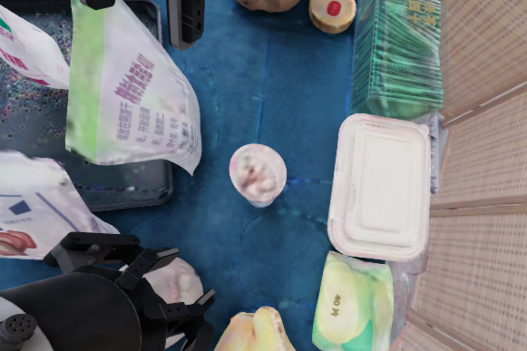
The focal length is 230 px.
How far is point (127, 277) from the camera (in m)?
0.164
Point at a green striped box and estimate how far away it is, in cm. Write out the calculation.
Location: (385, 43)
Endpoints: (355, 23), (448, 31)
Span in the image = √((448 - 355)² + (31 - 23)²) = 93 px
True span ≈ 13.1 cm
Depth = focal length · true span / span in the image = 230 · 13.1 / 93 = 32.4 cm
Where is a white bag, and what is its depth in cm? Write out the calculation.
Location: (103, 120)
Endpoints: (69, 77), (187, 80)
Span in the image = √((187 - 69)² + (80 - 77)²) = 118 px
True span ≈ 11.0 cm
Depth = focal length · true span / span in the image = 230 · 11.0 / 118 = 21.4 cm
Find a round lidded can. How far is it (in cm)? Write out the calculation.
Location: (331, 15)
Endpoints: (309, 8), (356, 8)
Span in the image = 356 - 309 = 47 px
True span ≈ 7.6 cm
Depth = focal length · true span / span in the image = 230 · 7.6 / 47 = 37.2 cm
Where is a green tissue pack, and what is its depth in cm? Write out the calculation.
Location: (356, 283)
Endpoints: (316, 305), (392, 318)
Span in the image = √((392 - 316)² + (318 - 305)²) = 77 px
True span ≈ 10.4 cm
Depth = focal length · true span / span in the image = 230 · 10.4 / 77 = 31.1 cm
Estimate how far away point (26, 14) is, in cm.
31.2
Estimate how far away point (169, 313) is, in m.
0.173
